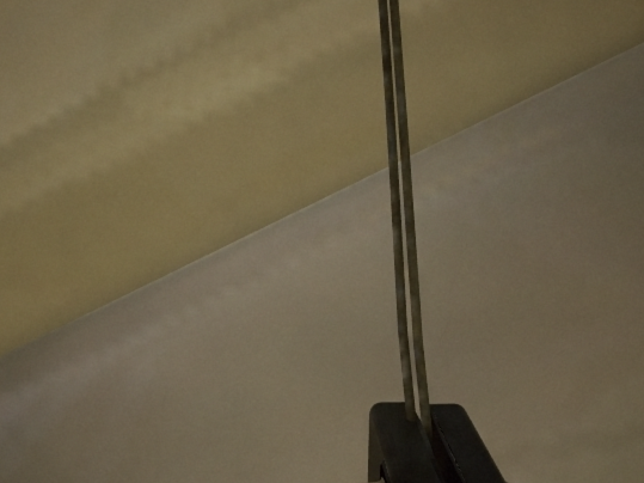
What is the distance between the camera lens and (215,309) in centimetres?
34.6

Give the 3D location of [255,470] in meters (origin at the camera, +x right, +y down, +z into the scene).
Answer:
(-0.022, 0.075, 0.309)

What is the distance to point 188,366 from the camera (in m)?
0.339

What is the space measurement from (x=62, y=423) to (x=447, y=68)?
0.635 ft

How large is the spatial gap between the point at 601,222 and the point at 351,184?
94 mm

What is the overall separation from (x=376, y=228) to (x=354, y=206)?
0.051 feet

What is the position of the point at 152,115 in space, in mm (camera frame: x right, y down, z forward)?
(-68, -50, 380)

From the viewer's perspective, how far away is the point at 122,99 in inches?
15.22

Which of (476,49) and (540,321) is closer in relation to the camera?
(540,321)

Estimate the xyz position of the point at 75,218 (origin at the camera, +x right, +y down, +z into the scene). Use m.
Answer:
(-0.101, -0.010, 0.386)

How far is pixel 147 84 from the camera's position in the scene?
1.262ft

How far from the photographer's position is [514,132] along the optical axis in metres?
0.329

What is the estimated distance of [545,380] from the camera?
281mm

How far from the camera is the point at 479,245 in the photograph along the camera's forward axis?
1.024 feet

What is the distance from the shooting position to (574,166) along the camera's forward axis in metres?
0.311

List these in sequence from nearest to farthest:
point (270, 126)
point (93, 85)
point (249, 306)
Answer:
point (249, 306) < point (270, 126) < point (93, 85)

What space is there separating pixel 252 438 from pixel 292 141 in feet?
0.376

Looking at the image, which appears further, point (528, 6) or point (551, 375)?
point (528, 6)

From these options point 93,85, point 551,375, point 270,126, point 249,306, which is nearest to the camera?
point 551,375

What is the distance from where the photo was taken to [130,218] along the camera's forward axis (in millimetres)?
380

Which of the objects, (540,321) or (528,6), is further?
(528,6)

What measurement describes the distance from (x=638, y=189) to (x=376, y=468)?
0.173 metres

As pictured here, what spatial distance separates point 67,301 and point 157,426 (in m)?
0.082
